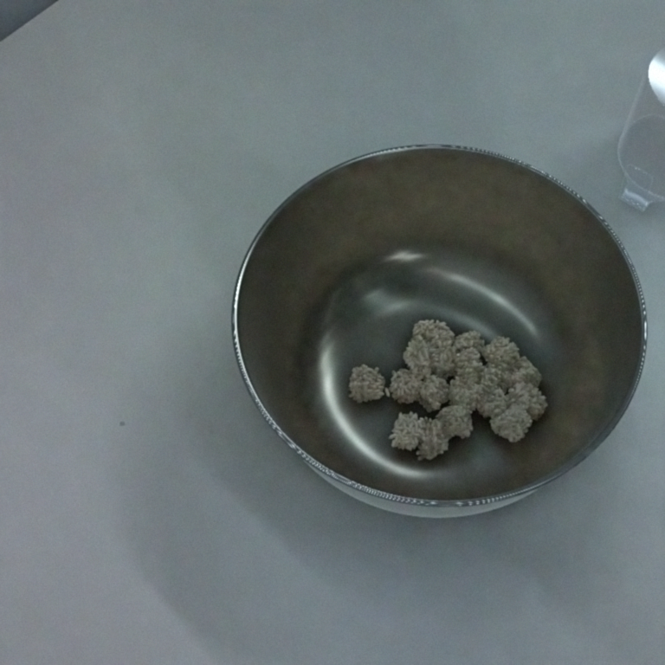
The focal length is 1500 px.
The camera is separated from the spot at 560,661 by 794 mm.
The 3D distance between the spot at 324,196 and the spot at 411,253 comes to 78 mm.
In camera coordinates, the spot at 324,196 has a depth of 844 mm.
The depth of the spot at 211,199 is 939 mm.
